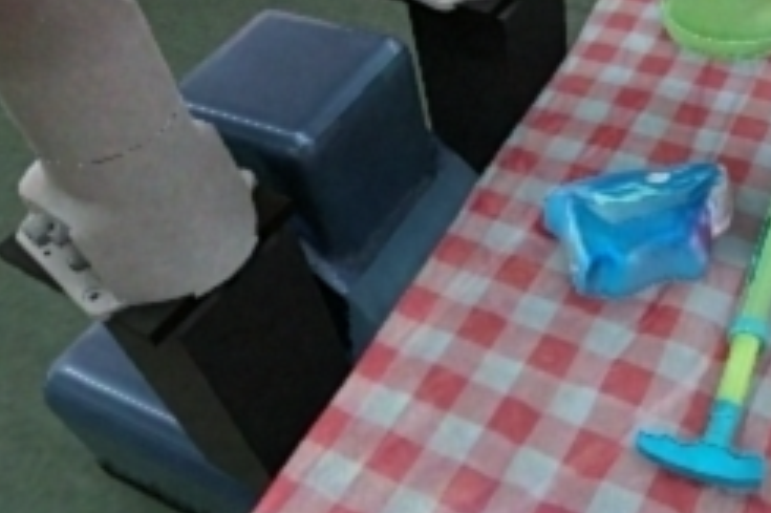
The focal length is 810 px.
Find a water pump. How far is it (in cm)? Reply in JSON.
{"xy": [712, 454], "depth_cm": 52.3}
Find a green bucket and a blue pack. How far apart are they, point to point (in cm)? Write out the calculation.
Green bucket: at (753, 17), depth ~ 79.4 cm
Blue pack: at (627, 253), depth ~ 62.2 cm
Difference in the image plane ~ 27.5 cm
Depth difference = 79.4 - 62.2 = 17.2 cm
Distance = sqrt(difference in the image plane**2 + depth difference**2) = sqrt(27.5**2 + 17.2**2) = 32.4 cm
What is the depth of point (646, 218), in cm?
63.3
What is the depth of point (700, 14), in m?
0.811
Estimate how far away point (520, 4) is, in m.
0.939
